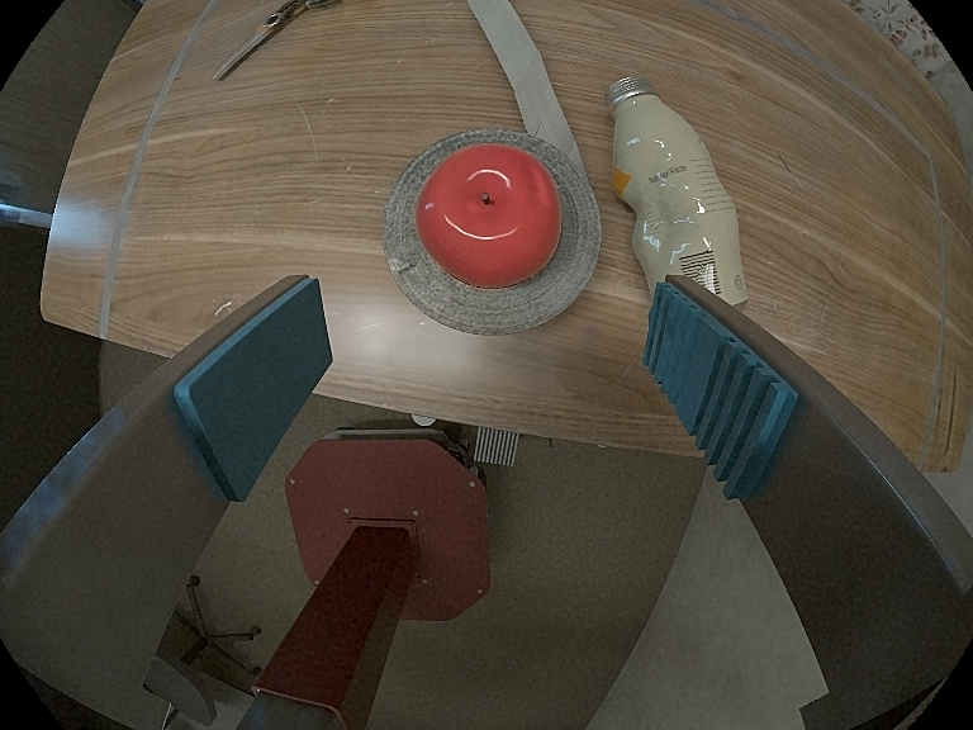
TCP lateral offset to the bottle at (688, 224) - Right by 4.7 in.
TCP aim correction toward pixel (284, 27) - Left by 8.0 in / up by 8.2 in.
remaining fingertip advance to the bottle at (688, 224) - 5.2 in.
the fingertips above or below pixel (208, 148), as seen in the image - Below.
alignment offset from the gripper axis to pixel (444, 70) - Left by 1.4 in / up by 4.7 in.
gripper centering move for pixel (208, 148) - Left by 10.3 in / up by 3.3 in.
